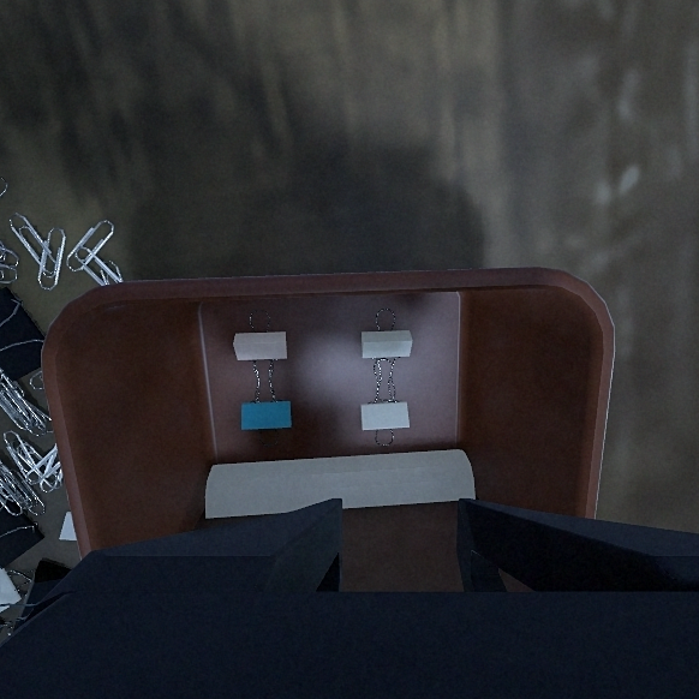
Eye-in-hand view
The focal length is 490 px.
How far away from the viewer does the teal binder clip near x=252, y=417 sit, in cm? 20.4 cm
What's the z-distance of the white binder clip near x=398, y=344 from the camera, in cm? 19.7 cm
Can you tell me whether the point at x=533, y=493 or the pale binder clip near x=263, y=348 is closer to the camera? the point at x=533, y=493
